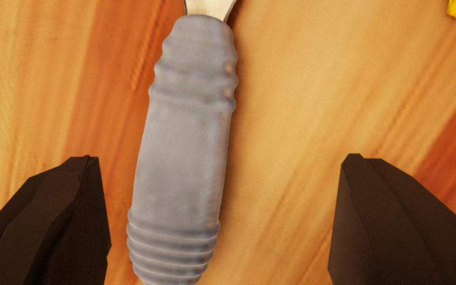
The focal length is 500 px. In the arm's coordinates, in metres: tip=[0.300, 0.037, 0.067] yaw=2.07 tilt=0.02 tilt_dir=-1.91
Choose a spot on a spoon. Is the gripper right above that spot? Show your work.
Spoon: pixel (180, 104)
Where the gripper would land: (220, 143)
Error right in the picture ≈ -0.009 m
Error up in the picture ≈ 0.009 m
Picture right, in the arm's axes = (cos(yaw), sin(yaw)) = (cos(2.07), sin(2.07)) = (-0.479, 0.878)
Picture up, in the arm's axes = (-sin(yaw), cos(yaw)) = (-0.878, -0.479)
Move = error right · picture right + error up · picture up = -0.009 · (-0.479, 0.878) + 0.009 · (-0.878, -0.479) = (-0.004, -0.012) m
Goal = tip + move = (0.300, 0.037) + (-0.004, -0.012) = (0.296, 0.025) m
Distance to move = √((-0.004)² + (-0.012)²) = 0.013 m
Lined up (within 0.02 m)? 0.013 < 0.02, so yes
